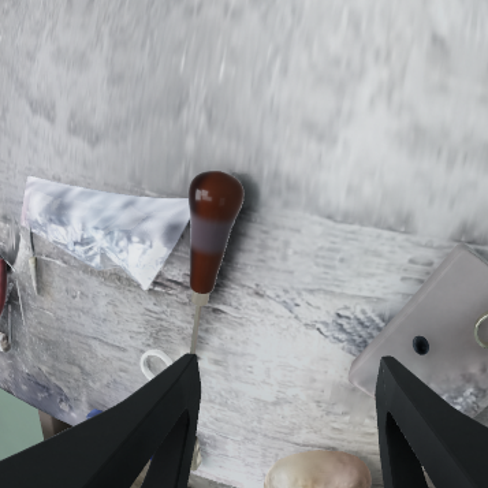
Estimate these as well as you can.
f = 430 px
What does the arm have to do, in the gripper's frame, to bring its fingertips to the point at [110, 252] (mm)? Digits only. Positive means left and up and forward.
(97, -23, 108)
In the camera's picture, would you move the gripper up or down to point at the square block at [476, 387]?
down
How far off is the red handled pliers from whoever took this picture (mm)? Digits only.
245
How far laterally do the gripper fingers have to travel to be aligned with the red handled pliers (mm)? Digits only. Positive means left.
191
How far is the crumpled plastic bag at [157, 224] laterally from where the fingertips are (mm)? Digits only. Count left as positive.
65
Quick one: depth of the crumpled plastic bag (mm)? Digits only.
207
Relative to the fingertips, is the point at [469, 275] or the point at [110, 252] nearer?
point at [469, 275]
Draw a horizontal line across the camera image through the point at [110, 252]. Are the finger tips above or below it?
below
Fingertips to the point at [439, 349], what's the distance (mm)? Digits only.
90
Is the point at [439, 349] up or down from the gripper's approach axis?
down
